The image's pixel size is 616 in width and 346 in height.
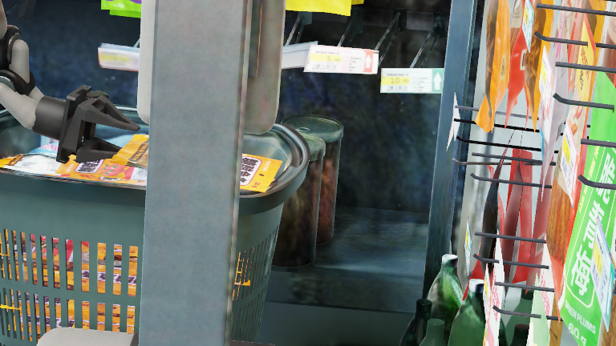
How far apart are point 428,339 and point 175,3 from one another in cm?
78.4

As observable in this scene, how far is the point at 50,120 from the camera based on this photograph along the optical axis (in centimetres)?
244.6

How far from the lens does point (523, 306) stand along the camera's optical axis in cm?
263.9

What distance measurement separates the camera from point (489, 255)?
7.824 ft

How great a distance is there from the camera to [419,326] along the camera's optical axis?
8.397 feet

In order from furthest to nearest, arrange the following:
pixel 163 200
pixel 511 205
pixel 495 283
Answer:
pixel 511 205 > pixel 163 200 > pixel 495 283

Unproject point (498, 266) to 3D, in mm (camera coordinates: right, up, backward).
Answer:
(227, -112, -2083)

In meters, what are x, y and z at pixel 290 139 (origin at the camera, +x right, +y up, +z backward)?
(-0.026, 0.050, -2.634)

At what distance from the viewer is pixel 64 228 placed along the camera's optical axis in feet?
7.96

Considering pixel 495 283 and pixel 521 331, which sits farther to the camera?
pixel 521 331

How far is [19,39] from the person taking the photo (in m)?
2.46

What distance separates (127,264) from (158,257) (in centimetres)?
43.0

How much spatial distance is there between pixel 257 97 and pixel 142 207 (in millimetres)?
378

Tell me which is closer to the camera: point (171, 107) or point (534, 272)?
point (171, 107)

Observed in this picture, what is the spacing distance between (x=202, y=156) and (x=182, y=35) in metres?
0.14

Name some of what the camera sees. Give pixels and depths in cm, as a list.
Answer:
- plastic basket (123,217): 240.9 cm

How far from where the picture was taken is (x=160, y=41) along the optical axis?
193.4 cm

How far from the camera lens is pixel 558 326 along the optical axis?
2.22 m
